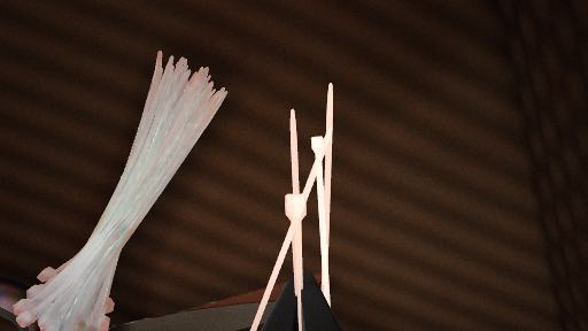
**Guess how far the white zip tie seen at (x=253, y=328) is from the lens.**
The distance between the lens and the white zip tie seen at (x=253, y=328) is 13.6 cm.

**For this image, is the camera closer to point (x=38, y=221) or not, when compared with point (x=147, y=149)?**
No

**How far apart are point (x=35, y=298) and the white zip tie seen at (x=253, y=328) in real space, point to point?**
Point (x=35, y=298) and the white zip tie seen at (x=253, y=328) sit about 7.6 cm from each other.

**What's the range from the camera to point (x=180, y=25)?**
The photo places point (x=180, y=25) at a depth of 11.9 cm.

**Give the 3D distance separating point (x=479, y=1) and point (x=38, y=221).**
Straight-line distance, point (x=479, y=1) to point (x=38, y=221): 17.5 cm.

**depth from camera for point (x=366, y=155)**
In camera coordinates, point (x=366, y=155) has a depth of 13.0 cm.

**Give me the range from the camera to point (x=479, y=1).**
Point (x=479, y=1) sits 11.6 cm from the camera.

